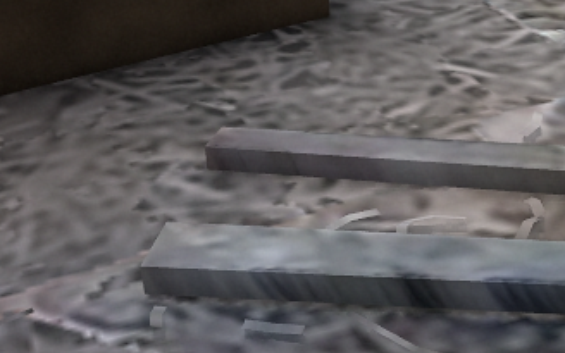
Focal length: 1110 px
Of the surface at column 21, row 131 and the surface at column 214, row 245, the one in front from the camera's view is the surface at column 214, row 245.
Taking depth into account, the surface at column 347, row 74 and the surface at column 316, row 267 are 7.0in apart.
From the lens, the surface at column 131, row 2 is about 21.1in away.
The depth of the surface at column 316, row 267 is 14.3in.
